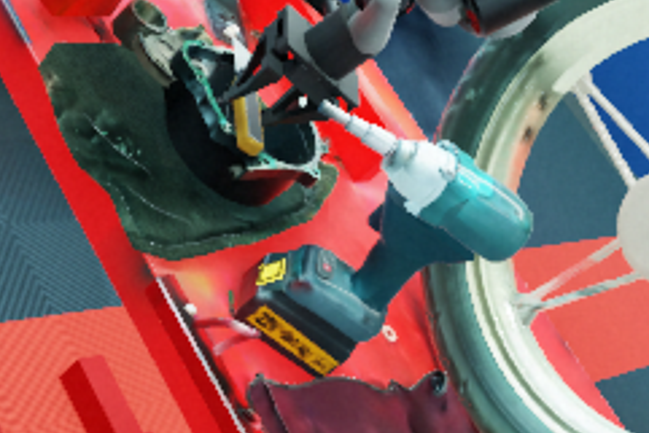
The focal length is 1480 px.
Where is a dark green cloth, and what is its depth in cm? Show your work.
Location: (130, 116)
Edges: (51, 103), (281, 233)
Apparent span = sqrt((281 - 51)^2 + (233 - 103)^2) = 264 px
True span: about 26.4 cm
Depth = focal length * true span / apparent span = 1480 * 26.4 / 264 = 148.0 cm
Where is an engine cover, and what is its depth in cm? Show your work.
Location: (289, 160)
Edges: (112, 21), (290, 182)
Apparent span = sqrt((290 - 112)^2 + (182 - 21)^2) = 240 px
True span: about 23.8 cm
Depth = focal length * true span / apparent span = 1480 * 23.8 / 240 = 146.8 cm
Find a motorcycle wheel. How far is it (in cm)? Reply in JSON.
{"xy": [488, 310], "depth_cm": 147.7}
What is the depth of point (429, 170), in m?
1.243
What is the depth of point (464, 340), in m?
1.471
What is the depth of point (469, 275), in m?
1.494
